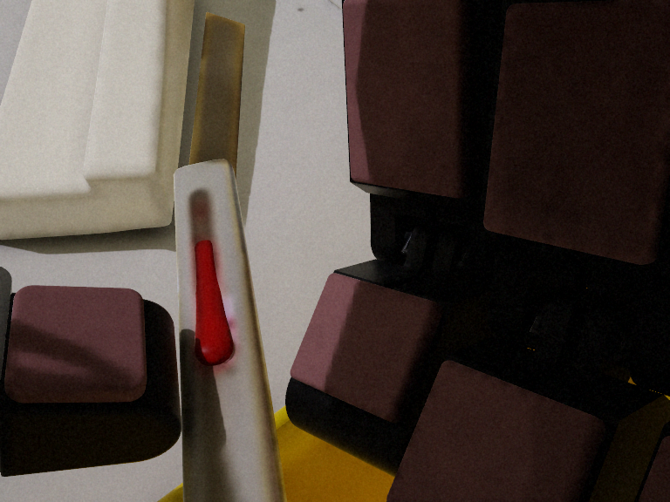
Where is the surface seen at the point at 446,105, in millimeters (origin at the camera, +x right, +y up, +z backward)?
(16, 21, -116)

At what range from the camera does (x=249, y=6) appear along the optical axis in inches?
13.44

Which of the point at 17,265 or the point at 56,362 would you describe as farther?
the point at 17,265

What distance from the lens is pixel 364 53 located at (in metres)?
0.12

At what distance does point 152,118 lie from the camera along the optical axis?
25.8 cm

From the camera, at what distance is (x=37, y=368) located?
0.395 ft

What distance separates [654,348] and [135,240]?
0.20 meters

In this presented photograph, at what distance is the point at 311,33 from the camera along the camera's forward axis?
1.083 feet

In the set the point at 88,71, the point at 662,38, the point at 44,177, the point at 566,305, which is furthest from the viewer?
the point at 88,71

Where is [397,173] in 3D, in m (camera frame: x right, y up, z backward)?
(0.010, 0.012, -0.126)

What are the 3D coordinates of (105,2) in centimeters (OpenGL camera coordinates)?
(-8.6, 9.4, -30.4)

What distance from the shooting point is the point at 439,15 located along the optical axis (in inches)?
4.44

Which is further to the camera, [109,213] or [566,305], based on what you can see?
[109,213]

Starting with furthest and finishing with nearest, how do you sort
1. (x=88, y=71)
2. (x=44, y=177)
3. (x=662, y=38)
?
(x=88, y=71), (x=44, y=177), (x=662, y=38)

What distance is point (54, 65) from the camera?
11.28 inches

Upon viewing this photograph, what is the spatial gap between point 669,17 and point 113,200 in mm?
201

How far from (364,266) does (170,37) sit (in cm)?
17.3

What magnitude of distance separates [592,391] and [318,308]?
49 mm

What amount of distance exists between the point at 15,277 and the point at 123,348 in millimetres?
156

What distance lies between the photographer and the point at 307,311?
0.25 metres

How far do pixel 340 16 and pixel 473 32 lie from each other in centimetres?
23.4

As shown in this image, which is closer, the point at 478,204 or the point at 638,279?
the point at 638,279

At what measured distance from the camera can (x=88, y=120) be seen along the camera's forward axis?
0.27 m
